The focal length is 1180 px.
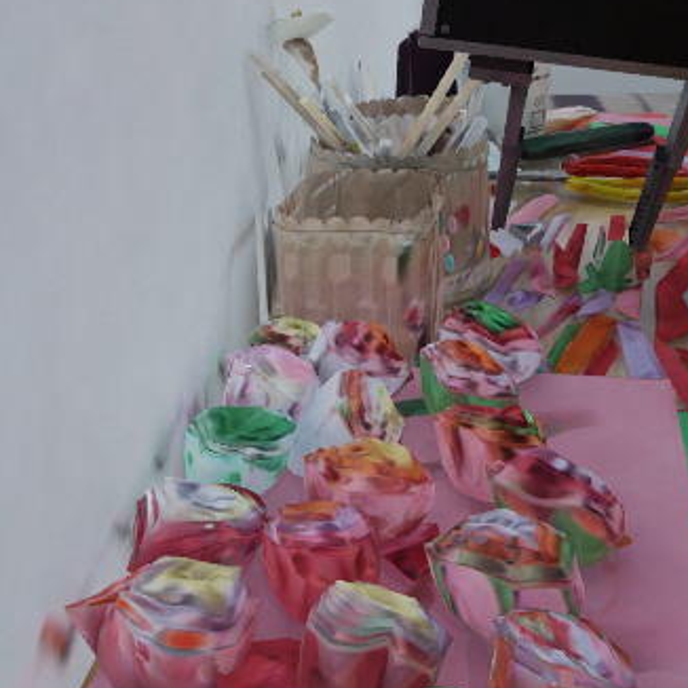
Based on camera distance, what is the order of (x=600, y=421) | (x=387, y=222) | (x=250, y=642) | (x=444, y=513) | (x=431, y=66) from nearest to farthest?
1. (x=250, y=642)
2. (x=444, y=513)
3. (x=600, y=421)
4. (x=387, y=222)
5. (x=431, y=66)

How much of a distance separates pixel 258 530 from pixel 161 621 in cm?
8.2

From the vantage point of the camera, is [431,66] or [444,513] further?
[431,66]

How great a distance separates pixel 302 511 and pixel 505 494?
79mm

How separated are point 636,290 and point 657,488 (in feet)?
0.888

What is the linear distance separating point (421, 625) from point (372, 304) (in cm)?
28.7

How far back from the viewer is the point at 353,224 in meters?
0.619

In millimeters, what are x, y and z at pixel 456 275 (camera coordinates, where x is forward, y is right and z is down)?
(752, 70, -43)

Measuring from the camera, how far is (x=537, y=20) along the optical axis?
46.9 centimetres

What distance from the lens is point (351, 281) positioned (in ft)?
2.080

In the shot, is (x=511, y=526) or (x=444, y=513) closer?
(x=511, y=526)

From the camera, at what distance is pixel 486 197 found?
76.3 centimetres

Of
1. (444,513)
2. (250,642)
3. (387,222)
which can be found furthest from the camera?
(387,222)

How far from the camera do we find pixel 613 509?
1.475 feet

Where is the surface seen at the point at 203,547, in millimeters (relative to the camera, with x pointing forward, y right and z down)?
(428, -51, 74)

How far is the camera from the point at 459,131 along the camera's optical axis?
2.630ft

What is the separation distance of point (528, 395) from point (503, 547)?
0.212 m

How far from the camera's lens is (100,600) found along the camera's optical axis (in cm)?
38.5

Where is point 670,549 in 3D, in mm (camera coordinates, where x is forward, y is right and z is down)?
(472, 125, 79)

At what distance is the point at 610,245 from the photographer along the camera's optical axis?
2.767ft

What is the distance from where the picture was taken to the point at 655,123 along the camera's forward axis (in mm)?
1181

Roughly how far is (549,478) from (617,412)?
0.476 feet
